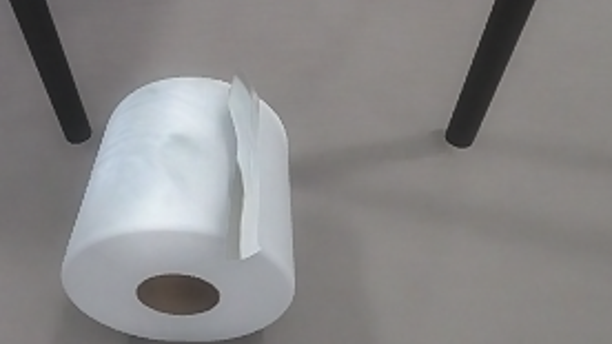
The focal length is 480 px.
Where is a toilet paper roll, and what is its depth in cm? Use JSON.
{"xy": [205, 211], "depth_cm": 20.7}
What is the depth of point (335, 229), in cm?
33.1
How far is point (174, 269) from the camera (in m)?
0.22
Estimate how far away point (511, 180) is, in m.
0.36
